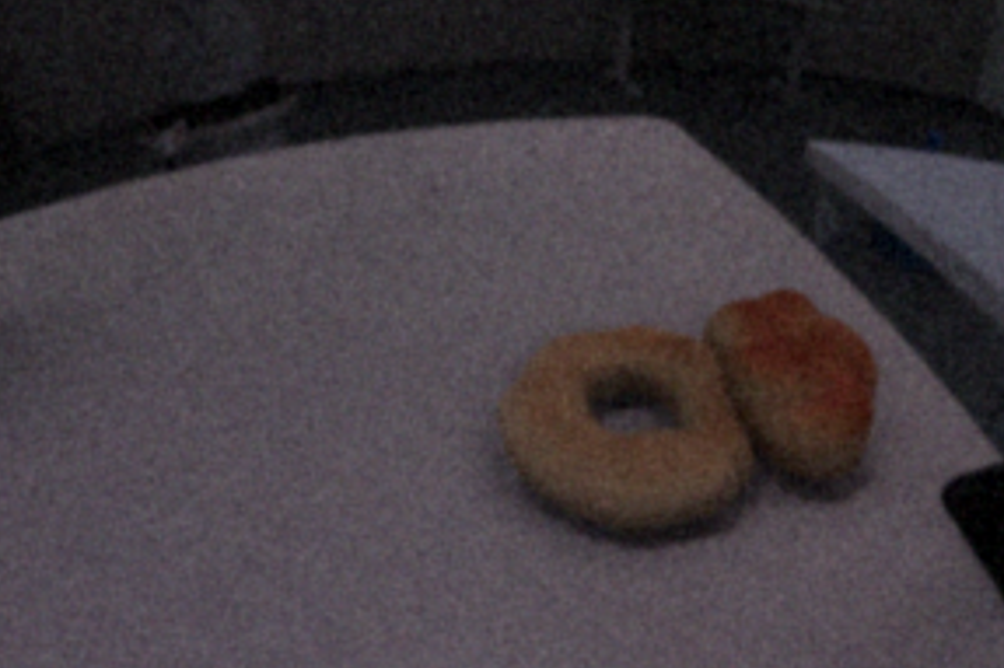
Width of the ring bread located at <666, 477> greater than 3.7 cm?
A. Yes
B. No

A

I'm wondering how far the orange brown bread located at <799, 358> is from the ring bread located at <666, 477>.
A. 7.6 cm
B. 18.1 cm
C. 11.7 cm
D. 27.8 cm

A

